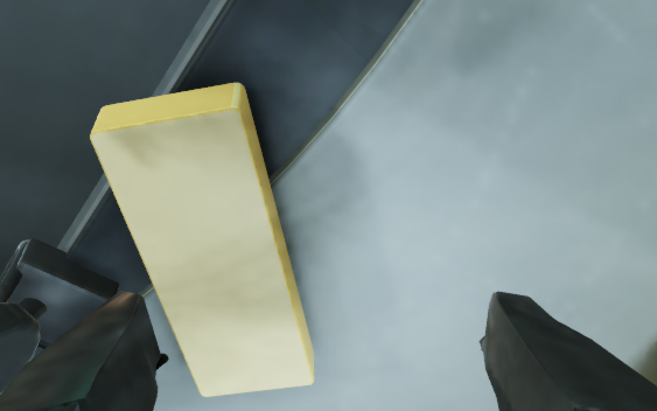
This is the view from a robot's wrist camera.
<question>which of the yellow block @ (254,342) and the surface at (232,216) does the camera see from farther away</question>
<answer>yellow block @ (254,342)</answer>
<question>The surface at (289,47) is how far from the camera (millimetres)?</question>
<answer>137</answer>
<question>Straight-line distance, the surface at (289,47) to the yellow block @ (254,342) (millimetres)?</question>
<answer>68</answer>
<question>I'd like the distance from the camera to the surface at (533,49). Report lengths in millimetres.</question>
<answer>138</answer>
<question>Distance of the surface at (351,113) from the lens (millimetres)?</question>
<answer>143</answer>
